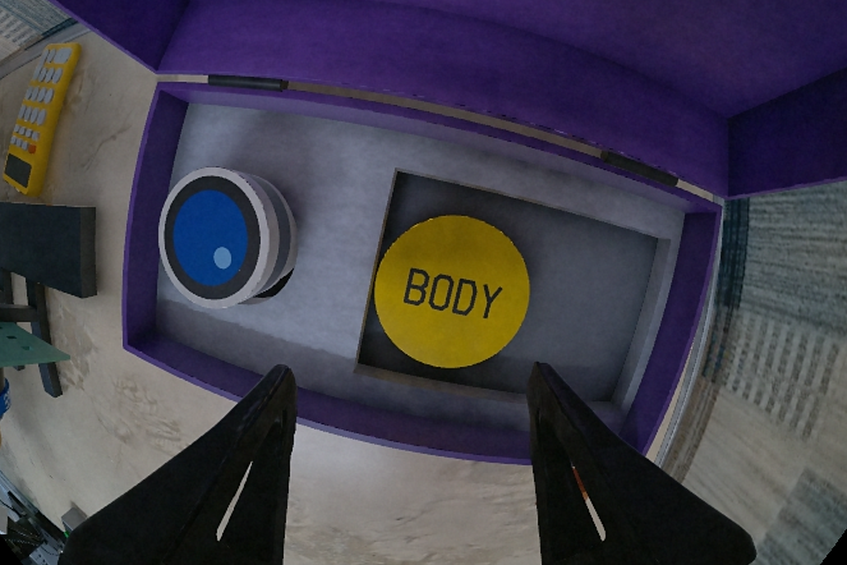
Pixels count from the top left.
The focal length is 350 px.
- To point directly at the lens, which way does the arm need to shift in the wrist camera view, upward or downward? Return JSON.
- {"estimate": "up"}
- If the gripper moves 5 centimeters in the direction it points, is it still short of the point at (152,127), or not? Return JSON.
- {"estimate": true}
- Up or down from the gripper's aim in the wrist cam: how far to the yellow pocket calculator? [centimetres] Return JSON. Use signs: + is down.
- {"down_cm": -6.2}
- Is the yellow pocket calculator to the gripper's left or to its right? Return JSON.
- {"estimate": "left"}
